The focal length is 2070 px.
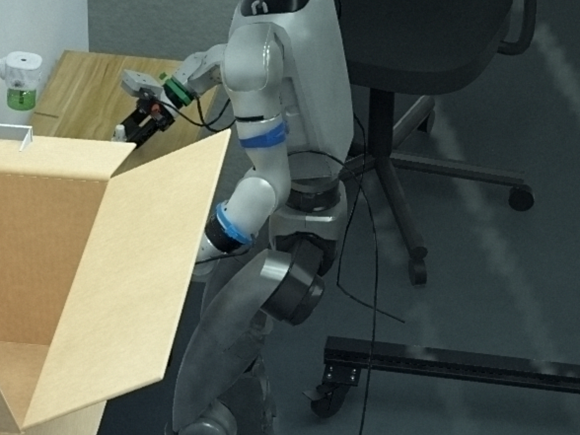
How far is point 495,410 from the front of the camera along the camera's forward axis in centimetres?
394.9

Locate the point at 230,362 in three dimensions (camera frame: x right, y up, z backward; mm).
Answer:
(-92, -224, -3191)

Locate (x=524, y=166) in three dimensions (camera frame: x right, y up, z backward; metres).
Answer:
(0.524, 0.114, -4.651)

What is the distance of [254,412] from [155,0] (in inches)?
33.43

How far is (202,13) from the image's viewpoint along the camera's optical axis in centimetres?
391.7

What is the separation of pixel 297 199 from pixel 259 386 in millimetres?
484

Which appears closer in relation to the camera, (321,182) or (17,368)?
(17,368)

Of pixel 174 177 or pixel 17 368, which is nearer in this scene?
pixel 174 177

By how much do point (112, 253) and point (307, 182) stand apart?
169.7 cm

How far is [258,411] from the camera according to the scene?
3.56m

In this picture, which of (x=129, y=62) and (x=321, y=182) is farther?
(x=129, y=62)

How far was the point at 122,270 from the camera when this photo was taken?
143.6cm

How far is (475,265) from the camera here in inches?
170.71

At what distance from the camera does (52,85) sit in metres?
3.62

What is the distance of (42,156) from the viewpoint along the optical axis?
63.62 inches

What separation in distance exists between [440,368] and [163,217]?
244.6cm

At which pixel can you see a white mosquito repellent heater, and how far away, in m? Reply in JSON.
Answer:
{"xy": [20, 75], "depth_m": 3.155}

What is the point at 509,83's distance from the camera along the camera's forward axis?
4946 mm
